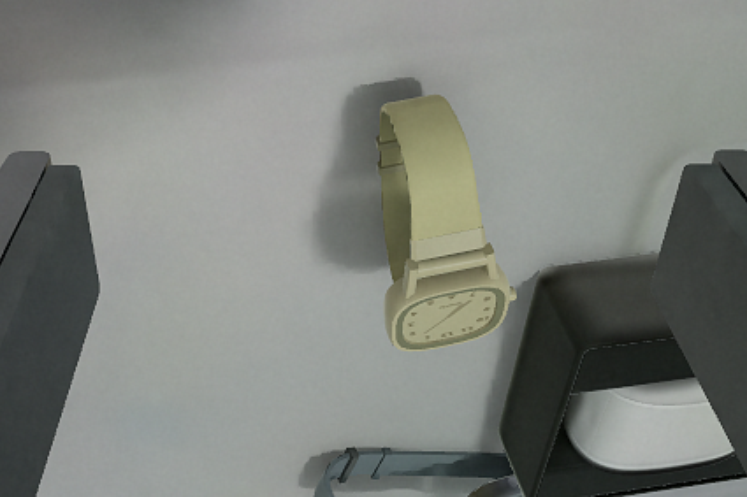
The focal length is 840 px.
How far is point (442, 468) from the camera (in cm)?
36.9
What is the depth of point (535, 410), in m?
0.315
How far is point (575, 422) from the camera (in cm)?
32.0
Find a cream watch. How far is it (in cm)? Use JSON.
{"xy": [436, 215], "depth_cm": 21.2}
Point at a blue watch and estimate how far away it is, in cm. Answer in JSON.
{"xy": [491, 468], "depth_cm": 37.6}
